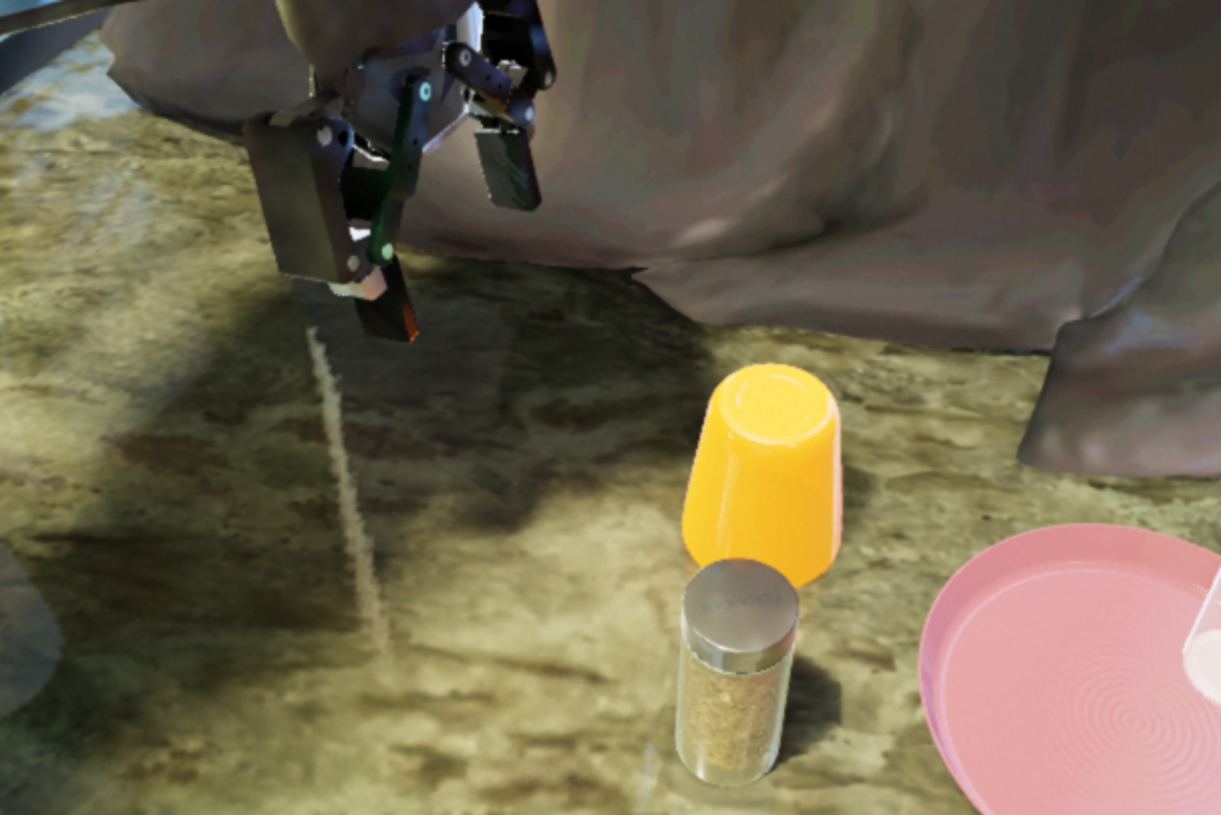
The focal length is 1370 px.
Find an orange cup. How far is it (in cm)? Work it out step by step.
Pixel: (741, 465)
Endpoints: (696, 455), (840, 487)
Size in pixels = sqrt((840 - 696)^2 + (487 - 455)^2) = 148 px
Actual size: about 6.6 cm
Depth = focal length * actual size / size in pixels = 1370 * 6.6 / 148 = 61.1 cm
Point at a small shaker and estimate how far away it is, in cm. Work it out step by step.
Pixel: (727, 731)
Endpoints: (678, 708), (784, 717)
Size in pixels = sqrt((784 - 678)^2 + (717 - 708)^2) = 106 px
Actual size: about 4.2 cm
Depth = focal length * actual size / size in pixels = 1370 * 4.2 / 106 = 54.3 cm
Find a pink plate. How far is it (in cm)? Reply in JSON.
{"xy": [1177, 775], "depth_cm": 55.7}
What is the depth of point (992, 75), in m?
0.754
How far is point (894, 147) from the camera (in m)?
0.803
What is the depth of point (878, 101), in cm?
77.8
